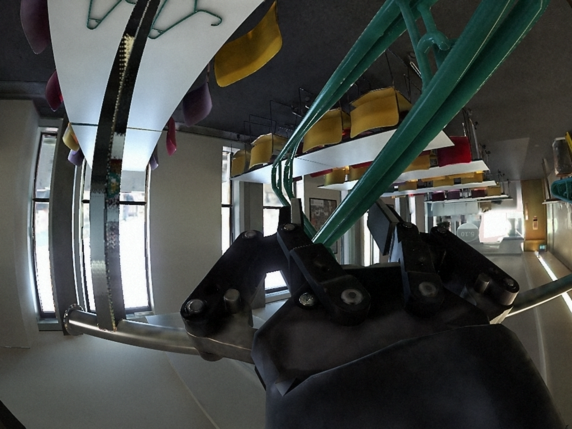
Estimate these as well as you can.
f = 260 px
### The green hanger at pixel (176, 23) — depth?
690 millimetres

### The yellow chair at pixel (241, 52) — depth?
1098 millimetres

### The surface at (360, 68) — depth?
137 millimetres

